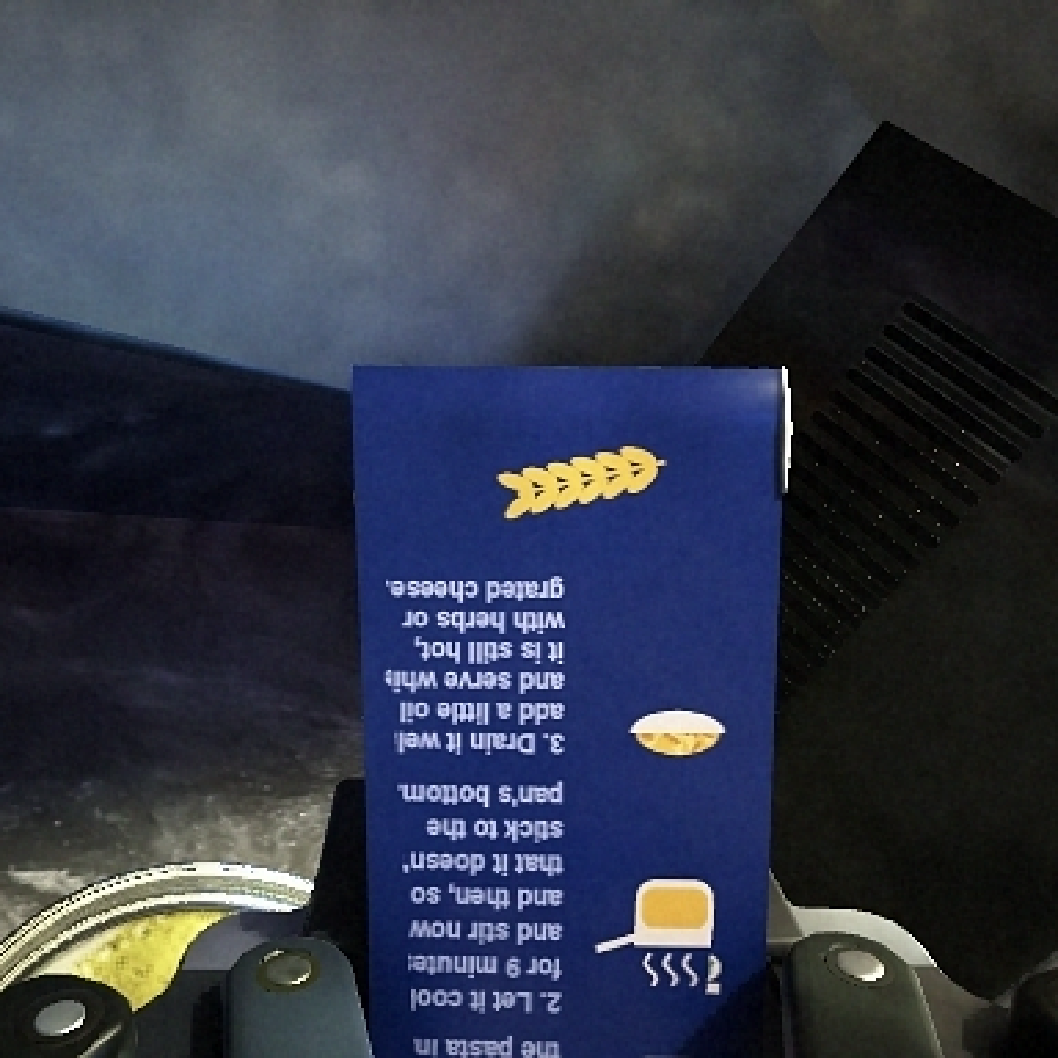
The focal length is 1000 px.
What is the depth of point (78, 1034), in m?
0.083
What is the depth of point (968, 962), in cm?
51.7
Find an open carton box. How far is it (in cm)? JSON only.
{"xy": [596, 866], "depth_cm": 9.7}
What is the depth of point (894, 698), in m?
0.544
